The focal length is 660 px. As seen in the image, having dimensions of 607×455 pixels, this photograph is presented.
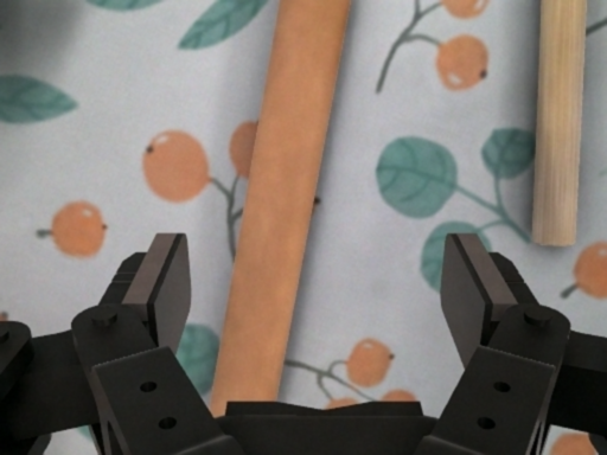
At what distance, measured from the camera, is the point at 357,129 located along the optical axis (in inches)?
10.82

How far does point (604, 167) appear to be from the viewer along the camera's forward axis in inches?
11.01

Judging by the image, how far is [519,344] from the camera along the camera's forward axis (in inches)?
4.58

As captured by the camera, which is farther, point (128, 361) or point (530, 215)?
point (530, 215)

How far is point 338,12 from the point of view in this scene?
0.245m

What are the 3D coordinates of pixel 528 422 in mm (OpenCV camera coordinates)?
(31, 27, 91)

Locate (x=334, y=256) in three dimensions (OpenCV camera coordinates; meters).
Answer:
(0.014, 0.012, 0.282)

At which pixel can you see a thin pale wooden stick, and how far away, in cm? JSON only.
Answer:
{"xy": [570, 20], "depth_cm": 25.3}

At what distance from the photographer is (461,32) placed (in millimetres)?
271

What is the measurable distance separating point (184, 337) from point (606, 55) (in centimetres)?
21.5

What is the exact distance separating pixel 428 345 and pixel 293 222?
8.7cm

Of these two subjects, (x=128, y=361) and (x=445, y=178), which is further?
(x=445, y=178)

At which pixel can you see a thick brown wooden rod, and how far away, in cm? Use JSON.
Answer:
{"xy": [242, 373], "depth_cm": 25.9}

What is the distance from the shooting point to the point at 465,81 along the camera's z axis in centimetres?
27.3

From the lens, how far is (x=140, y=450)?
0.086 meters

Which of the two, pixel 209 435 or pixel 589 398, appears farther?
pixel 589 398

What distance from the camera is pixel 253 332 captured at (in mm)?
257

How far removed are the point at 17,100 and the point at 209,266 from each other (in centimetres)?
10.4

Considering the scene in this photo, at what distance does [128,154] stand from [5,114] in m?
0.053
